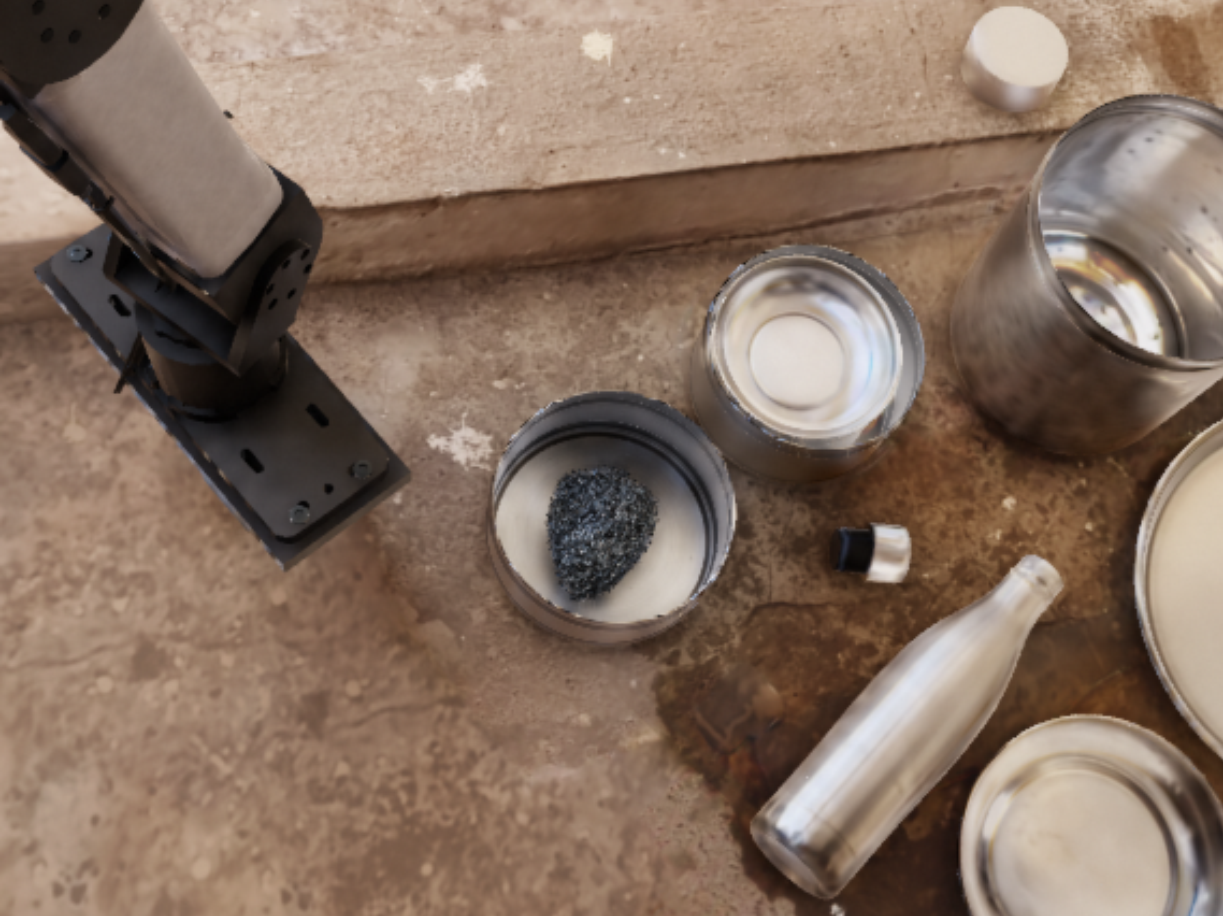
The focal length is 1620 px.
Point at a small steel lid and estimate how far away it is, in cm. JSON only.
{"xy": [1000, 48], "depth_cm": 105.0}
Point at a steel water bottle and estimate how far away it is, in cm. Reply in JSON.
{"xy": [873, 794], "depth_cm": 92.7}
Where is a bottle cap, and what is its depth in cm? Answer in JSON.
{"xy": [888, 557], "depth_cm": 100.8}
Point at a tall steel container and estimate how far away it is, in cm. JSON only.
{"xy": [1161, 185], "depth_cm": 105.3}
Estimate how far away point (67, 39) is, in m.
0.480
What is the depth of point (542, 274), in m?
1.065
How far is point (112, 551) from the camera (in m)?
0.957
